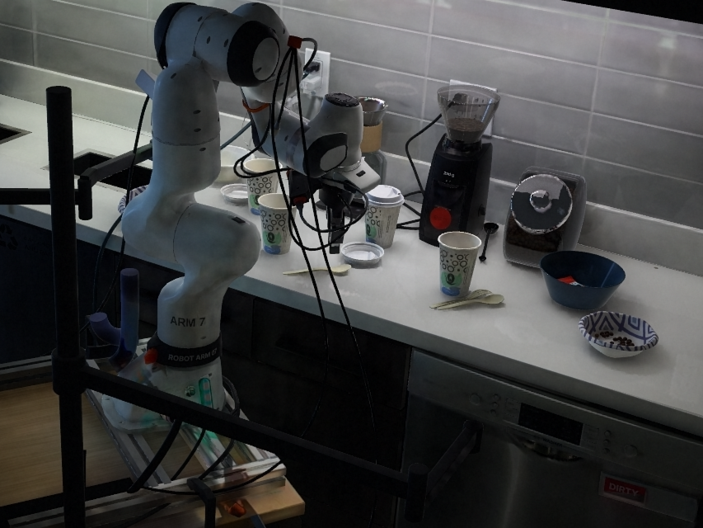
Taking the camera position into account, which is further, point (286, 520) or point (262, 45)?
point (286, 520)

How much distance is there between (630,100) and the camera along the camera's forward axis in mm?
2546

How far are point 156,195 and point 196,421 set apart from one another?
49.3 centimetres

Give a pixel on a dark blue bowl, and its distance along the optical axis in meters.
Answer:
(600,292), 2.362 meters

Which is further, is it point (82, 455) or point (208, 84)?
point (208, 84)

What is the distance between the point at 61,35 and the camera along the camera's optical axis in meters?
3.240

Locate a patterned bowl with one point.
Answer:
[607, 322]

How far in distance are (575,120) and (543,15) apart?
240 millimetres

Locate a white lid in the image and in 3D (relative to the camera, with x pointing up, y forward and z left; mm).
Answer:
(369, 253), at (22, 2565, -39)

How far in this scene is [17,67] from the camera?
3.336 m

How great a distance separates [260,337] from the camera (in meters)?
2.480

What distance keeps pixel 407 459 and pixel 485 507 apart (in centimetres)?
18.4

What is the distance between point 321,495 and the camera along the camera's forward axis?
2559 mm

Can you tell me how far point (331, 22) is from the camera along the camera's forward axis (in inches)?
111.20

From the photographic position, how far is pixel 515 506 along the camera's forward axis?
2300mm

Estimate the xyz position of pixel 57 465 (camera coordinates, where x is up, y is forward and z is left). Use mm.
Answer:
(-345, 2003, 503)

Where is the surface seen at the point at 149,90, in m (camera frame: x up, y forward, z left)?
(0.334, 2.259, 0.389)

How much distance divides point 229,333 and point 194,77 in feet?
2.679

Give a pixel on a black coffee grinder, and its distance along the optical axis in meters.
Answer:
(464,139), 2.563 meters

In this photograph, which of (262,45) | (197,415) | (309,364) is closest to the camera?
(197,415)

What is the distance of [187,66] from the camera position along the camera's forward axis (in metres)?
1.848
